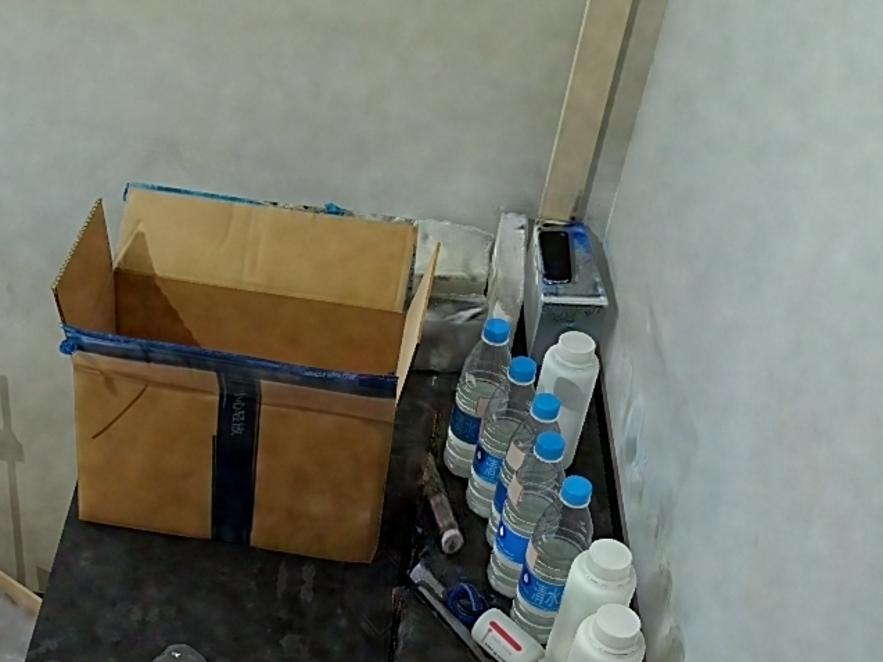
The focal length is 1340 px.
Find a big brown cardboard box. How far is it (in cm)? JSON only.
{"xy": [258, 387], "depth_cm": 138.4}
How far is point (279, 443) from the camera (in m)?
1.451
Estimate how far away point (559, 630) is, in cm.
140.9
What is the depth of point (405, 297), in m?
1.546
